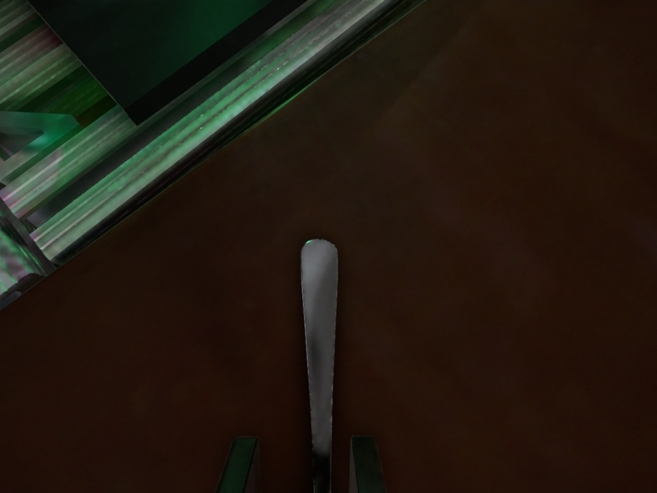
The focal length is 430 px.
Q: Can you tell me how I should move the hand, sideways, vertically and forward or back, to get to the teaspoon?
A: 3 mm right / 45 mm up / 41 mm forward.
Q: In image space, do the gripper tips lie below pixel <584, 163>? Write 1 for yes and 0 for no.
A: 1.
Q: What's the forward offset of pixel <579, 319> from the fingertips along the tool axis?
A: Roughly 35 mm.
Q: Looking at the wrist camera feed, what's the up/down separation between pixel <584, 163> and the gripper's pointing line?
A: 80 mm up.
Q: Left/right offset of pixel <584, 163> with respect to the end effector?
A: 103 mm right.
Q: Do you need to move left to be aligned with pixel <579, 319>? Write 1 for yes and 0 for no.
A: 0
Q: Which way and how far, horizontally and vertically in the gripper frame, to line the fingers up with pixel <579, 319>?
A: 93 mm right / 28 mm up.
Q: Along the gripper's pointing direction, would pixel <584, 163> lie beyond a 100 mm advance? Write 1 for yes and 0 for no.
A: 0
